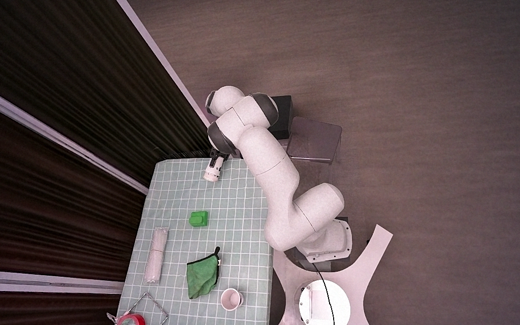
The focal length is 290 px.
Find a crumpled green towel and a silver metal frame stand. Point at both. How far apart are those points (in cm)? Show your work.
Crumpled green towel: at (205, 279), depth ≈ 112.1 cm
Silver metal frame stand: at (164, 313), depth ≈ 114.2 cm
Gap across the image ≈ 22.2 cm
Depth gap = 114.2 - 112.1 = 2.1 cm
Straight-line distance = √(gap across the image² + depth gap²) = √(22.2² + 2.1²) = 22.3 cm
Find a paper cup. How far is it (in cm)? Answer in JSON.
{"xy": [217, 168], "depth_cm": 129.4}
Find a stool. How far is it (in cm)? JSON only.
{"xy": [319, 142], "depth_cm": 157.2}
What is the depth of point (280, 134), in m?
2.075
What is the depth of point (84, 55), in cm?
106.4
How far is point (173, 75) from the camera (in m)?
1.332
